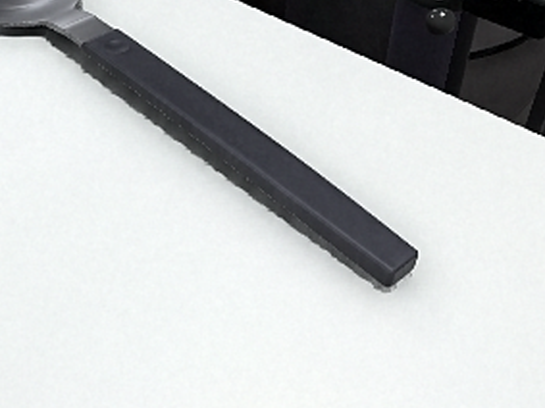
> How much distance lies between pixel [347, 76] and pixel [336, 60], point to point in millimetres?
The estimated distance from pixel [336, 60] to pixel [347, 76] is 8 mm.
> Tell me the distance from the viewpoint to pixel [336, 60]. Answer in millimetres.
The camera's distance to pixel [336, 60] comes out to 255 mm.
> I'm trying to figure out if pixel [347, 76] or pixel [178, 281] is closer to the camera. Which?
Of pixel [347, 76] and pixel [178, 281], the lower depth value goes to pixel [178, 281].
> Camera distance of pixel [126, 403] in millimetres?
From the lens, pixel [126, 403] is about 167 mm away.
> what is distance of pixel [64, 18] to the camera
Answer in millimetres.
In camera coordinates, pixel [64, 18] has a depth of 249 mm.
